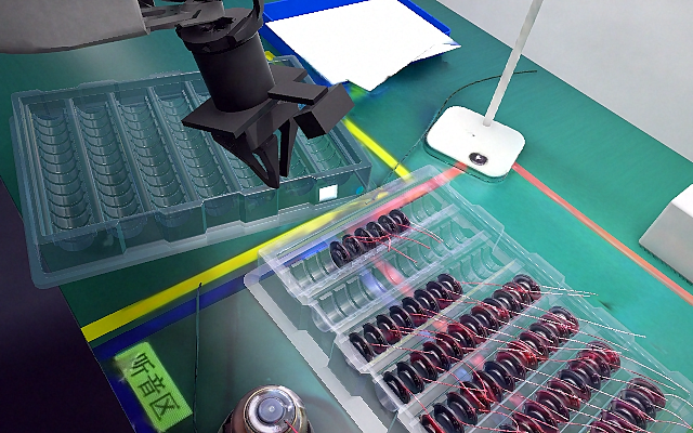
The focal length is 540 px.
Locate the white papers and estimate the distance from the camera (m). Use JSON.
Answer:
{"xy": [348, 23], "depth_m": 0.989}

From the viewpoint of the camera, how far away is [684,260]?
0.729 meters

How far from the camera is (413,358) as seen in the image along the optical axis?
0.574 meters

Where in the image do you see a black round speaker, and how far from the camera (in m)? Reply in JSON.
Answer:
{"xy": [338, 251], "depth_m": 0.648}

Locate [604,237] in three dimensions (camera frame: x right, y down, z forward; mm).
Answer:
(368, 30, 775)

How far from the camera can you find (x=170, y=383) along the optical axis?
54.7cm

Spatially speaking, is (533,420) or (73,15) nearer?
(73,15)

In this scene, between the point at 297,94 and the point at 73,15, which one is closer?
the point at 73,15

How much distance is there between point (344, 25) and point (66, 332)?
39.86 inches

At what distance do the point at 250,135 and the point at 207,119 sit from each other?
42 mm

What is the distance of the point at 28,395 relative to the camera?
1.240 meters

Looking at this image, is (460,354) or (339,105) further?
(460,354)

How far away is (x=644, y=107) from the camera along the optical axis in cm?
95.3

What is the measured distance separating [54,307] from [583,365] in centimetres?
129.3

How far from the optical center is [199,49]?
425 mm

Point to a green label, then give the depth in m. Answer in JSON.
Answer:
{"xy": [155, 391], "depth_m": 0.539}

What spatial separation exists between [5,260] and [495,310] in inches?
54.46

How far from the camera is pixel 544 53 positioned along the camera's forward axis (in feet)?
3.487

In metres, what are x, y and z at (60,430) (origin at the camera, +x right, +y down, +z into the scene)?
(-0.632, 0.472, 1.199)

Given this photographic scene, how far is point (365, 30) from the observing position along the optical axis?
97.9cm
